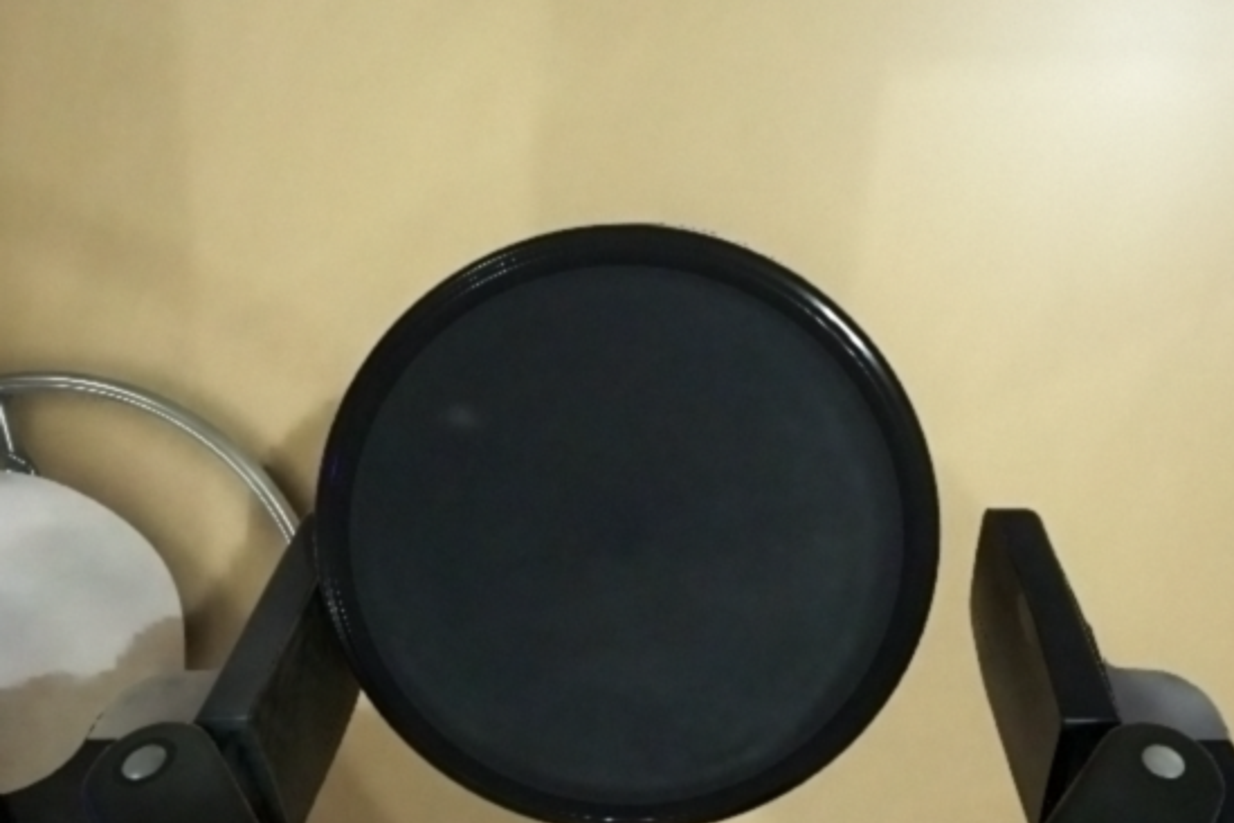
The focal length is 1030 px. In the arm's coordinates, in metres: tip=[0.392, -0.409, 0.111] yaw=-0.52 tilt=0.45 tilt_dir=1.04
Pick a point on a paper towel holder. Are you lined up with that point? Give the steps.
Paper towel holder: at (12, 464)
Where the gripper would land: (690, 418)
Offset right in the picture ≈ -0.159 m
Offset up in the picture ≈ -0.012 m
Picture right, in the arm's axes = (cos(yaw), sin(yaw)) = (cos(-0.52), sin(-0.52)) = (0.868, -0.497)
Picture up, in the arm's axes = (-sin(yaw), cos(yaw)) = (0.497, 0.868)
Move = offset right × picture right + offset up × picture up = -0.159 × (0.868, -0.497) + (-0.012) × (0.497, 0.868) = (-0.144, 0.069) m
New position = tip + move = (0.392, -0.409) + (-0.144, 0.069) = (0.248, -0.340) m
Length of the move = √((-0.144)² + 0.069²) = 0.160 m
Lined up (within 0.02 m)? 0.160 ≥ 0.02, so no
